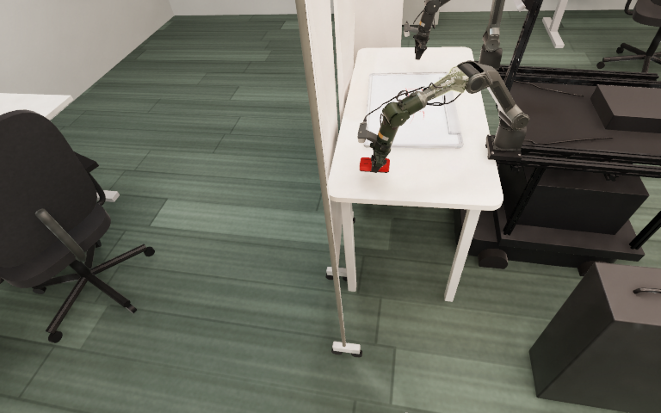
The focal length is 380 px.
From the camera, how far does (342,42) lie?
65.29 inches

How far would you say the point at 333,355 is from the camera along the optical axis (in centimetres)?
172.2

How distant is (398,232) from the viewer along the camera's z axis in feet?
7.152

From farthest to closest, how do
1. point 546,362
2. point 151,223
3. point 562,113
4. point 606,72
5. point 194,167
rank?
1. point 194,167
2. point 151,223
3. point 606,72
4. point 562,113
5. point 546,362

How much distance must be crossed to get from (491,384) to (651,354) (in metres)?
0.619

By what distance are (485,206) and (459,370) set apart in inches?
31.35

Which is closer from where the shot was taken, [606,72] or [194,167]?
[606,72]

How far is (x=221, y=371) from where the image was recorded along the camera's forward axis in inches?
67.51

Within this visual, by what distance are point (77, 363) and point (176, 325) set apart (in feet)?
1.546

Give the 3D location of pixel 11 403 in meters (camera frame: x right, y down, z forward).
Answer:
(-1.430, 0.882, 1.692)

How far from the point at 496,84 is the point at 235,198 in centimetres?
176.5

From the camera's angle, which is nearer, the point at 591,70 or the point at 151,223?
the point at 591,70

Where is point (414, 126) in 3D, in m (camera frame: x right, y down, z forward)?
(0.356, -0.341, 1.601)

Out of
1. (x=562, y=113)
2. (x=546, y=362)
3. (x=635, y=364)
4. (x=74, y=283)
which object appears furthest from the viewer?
(x=74, y=283)

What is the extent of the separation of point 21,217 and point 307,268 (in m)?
1.254

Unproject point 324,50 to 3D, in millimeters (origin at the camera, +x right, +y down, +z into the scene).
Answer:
(-20, -548, 1325)

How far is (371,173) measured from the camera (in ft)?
4.704

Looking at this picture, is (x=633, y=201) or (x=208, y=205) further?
(x=208, y=205)

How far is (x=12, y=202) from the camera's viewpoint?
4.456 feet

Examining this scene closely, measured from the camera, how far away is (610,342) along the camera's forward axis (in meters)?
1.126

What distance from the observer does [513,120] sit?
1.282m

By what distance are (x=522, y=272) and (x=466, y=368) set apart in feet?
2.034

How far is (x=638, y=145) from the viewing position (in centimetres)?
147.3
